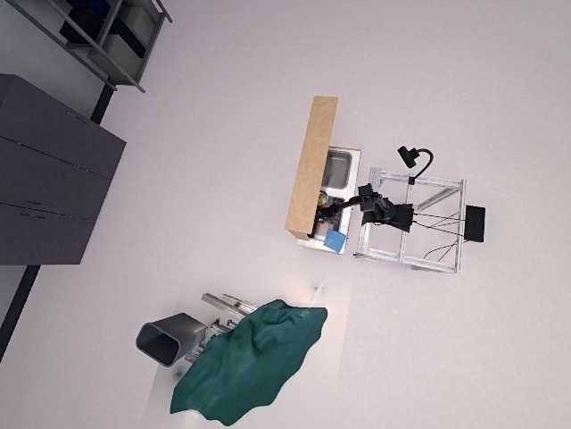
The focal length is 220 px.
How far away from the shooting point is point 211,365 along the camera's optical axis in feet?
5.217

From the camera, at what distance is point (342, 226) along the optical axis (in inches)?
48.93

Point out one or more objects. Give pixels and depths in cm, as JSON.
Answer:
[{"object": "green sheet", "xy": [270, 359], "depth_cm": 152.7}, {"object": "blue cloth", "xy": [337, 243], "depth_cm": 121.6}]

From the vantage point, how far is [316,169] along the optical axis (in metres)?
0.898

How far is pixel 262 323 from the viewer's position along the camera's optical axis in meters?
1.586

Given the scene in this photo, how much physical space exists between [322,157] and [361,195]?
8.97 inches

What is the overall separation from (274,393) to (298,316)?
58.4 cm

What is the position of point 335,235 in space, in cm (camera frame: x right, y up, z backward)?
(28.7, -11.9, -122.7)

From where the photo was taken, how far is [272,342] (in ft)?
5.104

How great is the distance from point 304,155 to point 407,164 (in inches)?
16.16

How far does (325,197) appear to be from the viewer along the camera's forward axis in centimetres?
129.2

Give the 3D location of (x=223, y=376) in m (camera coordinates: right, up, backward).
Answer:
(-0.453, -1.183, -1.573)

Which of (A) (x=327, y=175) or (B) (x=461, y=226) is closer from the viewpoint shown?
(B) (x=461, y=226)

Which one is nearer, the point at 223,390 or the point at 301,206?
the point at 301,206

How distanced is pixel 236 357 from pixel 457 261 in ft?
5.040

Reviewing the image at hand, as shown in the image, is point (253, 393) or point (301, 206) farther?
point (253, 393)

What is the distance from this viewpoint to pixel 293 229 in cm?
86.0

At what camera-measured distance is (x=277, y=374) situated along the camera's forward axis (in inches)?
59.74
